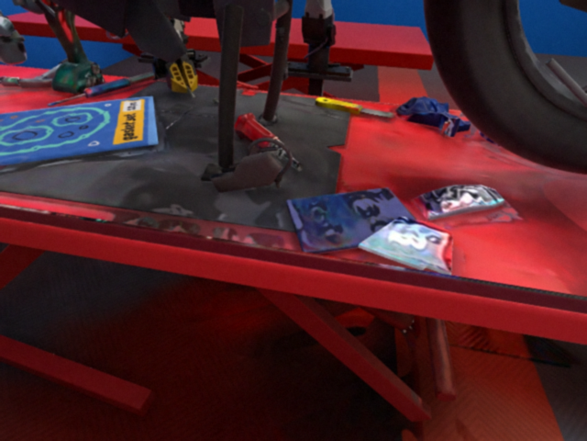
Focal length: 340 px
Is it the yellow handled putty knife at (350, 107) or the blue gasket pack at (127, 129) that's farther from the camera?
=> the yellow handled putty knife
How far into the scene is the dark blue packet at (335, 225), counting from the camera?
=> 17.7 inches
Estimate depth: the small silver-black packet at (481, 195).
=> 20.1 inches
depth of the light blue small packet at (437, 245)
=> 16.5 inches
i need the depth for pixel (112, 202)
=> 19.0 inches
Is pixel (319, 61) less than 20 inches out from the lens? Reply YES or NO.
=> NO
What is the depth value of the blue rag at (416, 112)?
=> 29.3 inches
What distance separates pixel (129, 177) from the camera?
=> 21.0 inches
